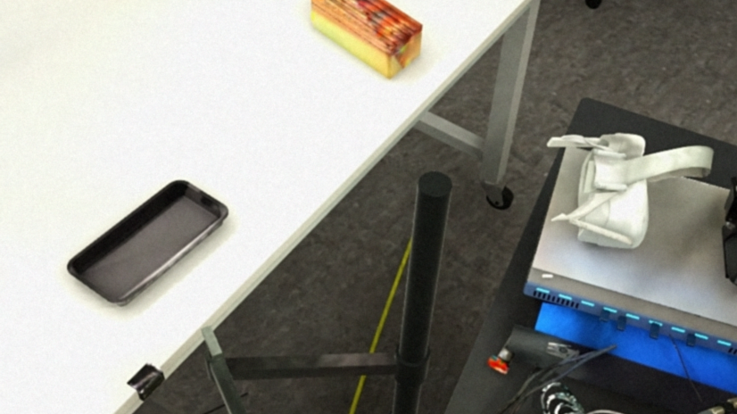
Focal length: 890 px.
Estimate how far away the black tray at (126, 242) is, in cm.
139.4
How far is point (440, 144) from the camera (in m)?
2.698
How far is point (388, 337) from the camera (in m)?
2.229
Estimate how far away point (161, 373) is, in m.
1.236
